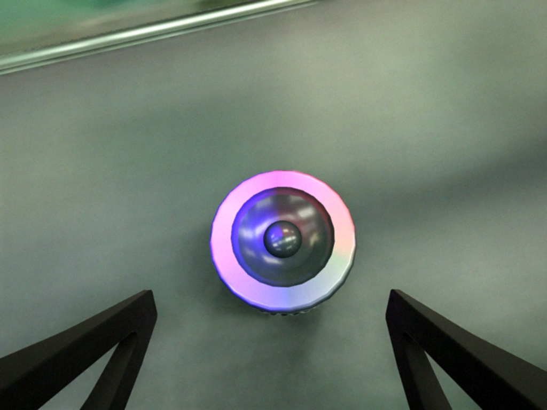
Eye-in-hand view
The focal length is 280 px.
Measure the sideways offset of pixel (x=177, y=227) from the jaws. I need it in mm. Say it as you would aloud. Left: sixty-three millimetres
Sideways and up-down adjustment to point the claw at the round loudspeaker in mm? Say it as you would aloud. Right: sixteen millimetres, up: seventeen millimetres
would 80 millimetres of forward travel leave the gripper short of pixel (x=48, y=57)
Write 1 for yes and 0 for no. 1
